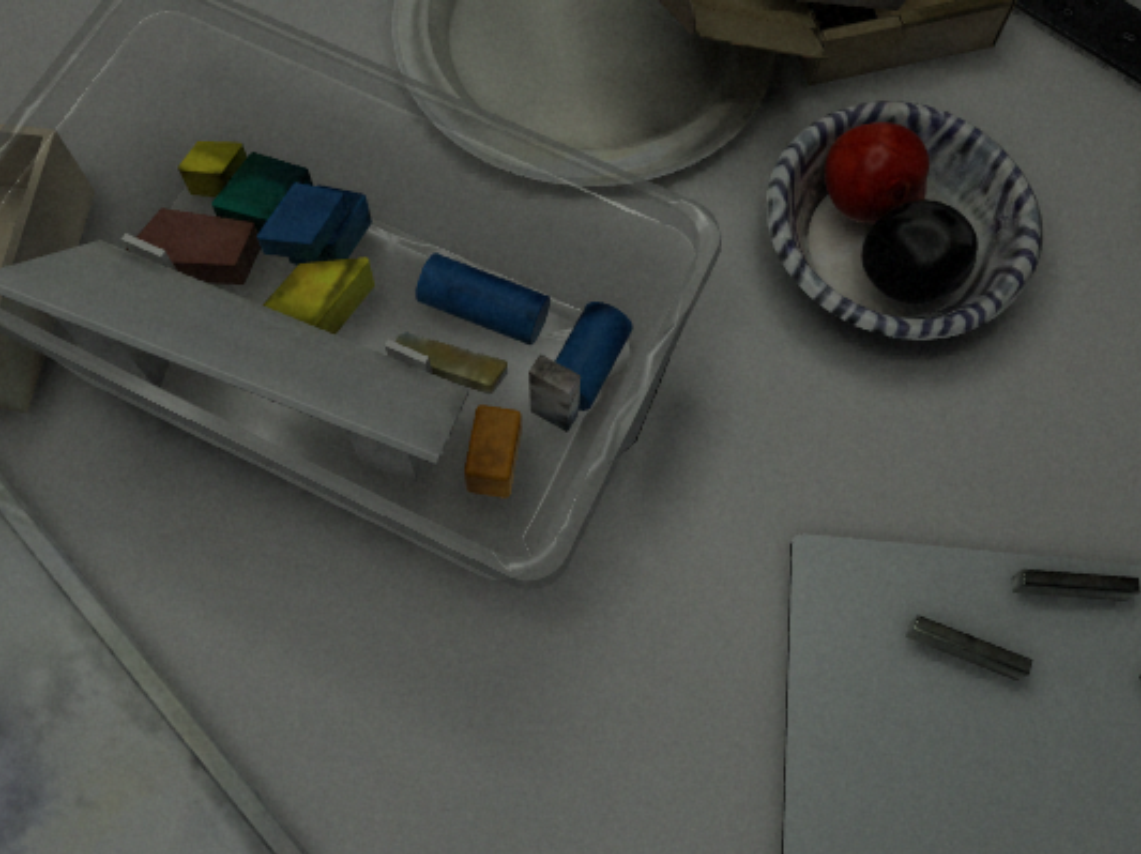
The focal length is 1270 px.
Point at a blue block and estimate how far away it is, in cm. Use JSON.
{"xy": [292, 227], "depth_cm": 67.6}
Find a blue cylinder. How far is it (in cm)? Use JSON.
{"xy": [604, 337], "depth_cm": 67.6}
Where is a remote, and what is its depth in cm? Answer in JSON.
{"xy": [1120, 28], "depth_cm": 78.5}
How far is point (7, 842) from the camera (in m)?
0.59
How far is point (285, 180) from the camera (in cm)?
70.8
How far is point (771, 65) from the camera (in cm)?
76.6
